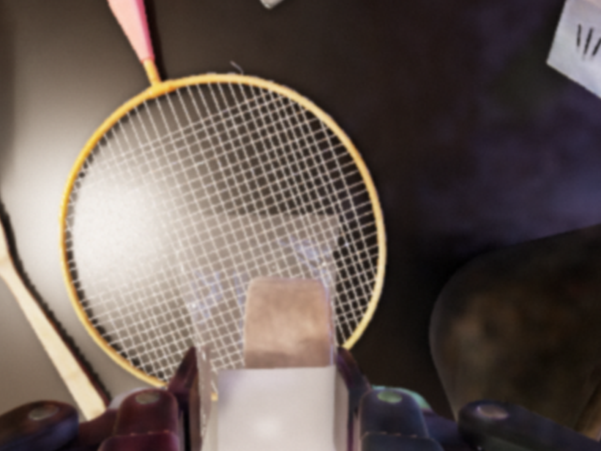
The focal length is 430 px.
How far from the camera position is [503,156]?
400 millimetres

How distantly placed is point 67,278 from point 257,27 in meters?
0.283

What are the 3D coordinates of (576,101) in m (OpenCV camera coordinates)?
(0.235, -0.104, 0.402)

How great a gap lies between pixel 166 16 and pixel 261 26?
0.276 feet

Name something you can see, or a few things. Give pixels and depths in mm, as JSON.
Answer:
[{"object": "packet", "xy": [278, 412], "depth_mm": 108}]

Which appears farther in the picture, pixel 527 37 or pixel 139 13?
pixel 527 37

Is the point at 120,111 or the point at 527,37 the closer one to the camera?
the point at 120,111

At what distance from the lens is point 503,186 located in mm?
401

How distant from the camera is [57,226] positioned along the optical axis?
0.382 metres

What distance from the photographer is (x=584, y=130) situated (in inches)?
15.87

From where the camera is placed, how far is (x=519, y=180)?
1.317 ft

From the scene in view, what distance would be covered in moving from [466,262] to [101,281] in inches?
13.33

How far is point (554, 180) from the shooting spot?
40.3cm

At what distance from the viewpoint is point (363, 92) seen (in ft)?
1.290

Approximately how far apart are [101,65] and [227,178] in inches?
5.96

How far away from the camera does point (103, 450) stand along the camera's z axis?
5.6cm

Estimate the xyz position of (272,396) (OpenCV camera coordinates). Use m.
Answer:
(-0.008, 0.045, 0.107)
